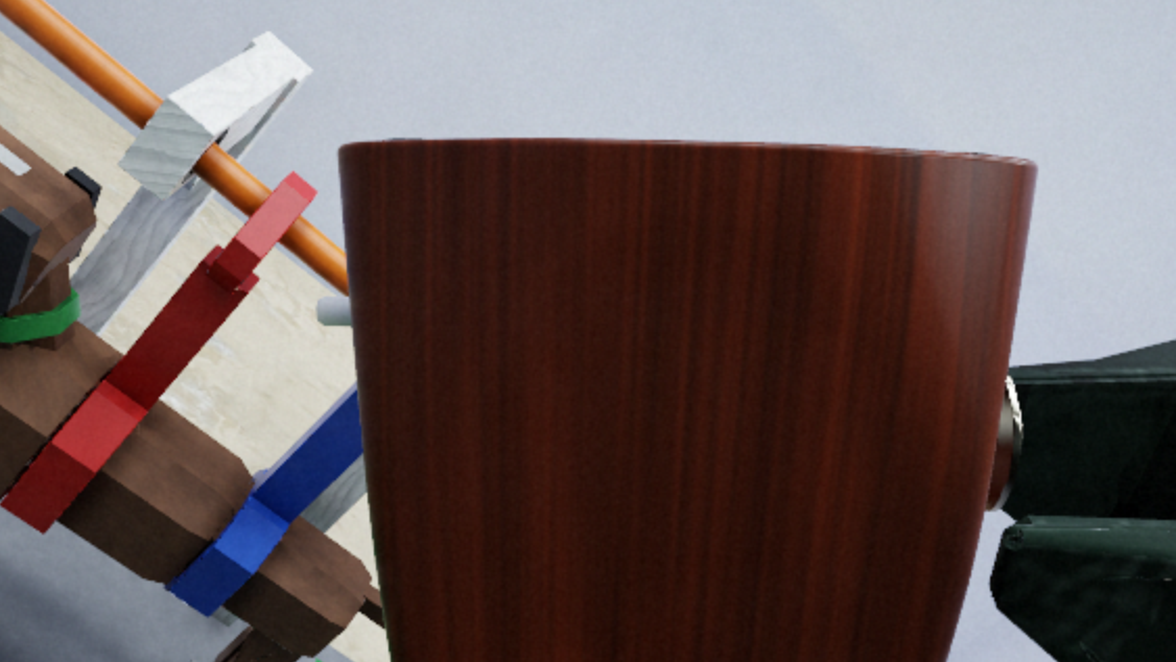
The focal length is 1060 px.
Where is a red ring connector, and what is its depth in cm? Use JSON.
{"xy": [42, 481], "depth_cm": 30.4}
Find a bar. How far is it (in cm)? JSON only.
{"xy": [122, 90], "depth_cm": 26.9}
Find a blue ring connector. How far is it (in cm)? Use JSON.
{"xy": [216, 569], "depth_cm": 32.2}
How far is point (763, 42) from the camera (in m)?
0.64
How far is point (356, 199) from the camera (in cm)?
12.5
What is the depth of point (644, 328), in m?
0.12
